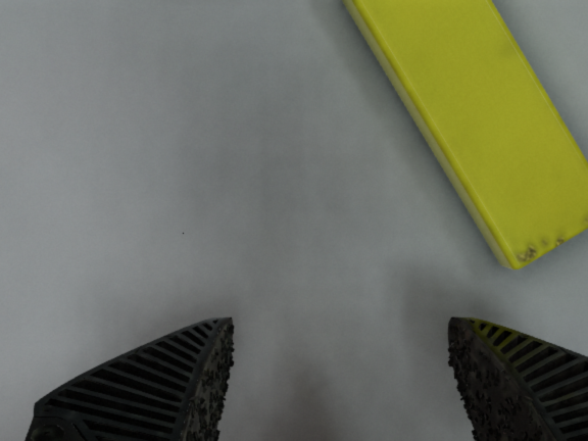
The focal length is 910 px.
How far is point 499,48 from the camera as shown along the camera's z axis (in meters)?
0.232

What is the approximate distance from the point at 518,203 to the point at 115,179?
4.17 inches

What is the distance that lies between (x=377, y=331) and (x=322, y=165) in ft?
0.155

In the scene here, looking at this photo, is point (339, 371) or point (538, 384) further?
point (339, 371)

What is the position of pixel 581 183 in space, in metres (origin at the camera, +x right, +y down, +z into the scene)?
(0.073, -0.009, 0.234)

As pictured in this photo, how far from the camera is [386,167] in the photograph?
0.248m

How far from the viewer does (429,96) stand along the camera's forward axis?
9.15 inches

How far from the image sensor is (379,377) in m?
0.250

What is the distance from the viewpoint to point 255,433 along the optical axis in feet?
0.818

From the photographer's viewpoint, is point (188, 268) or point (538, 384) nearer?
point (538, 384)

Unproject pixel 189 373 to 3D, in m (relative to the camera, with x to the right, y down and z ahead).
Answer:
(-0.019, 0.027, 0.161)

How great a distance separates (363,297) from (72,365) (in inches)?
3.21

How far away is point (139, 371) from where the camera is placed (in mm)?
163

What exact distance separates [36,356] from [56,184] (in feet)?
0.155

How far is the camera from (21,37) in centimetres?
24.4

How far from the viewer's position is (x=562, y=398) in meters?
0.155

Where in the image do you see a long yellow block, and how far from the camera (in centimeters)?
(517,191), 23.4 centimeters

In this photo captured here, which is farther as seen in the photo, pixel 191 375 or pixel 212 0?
pixel 212 0
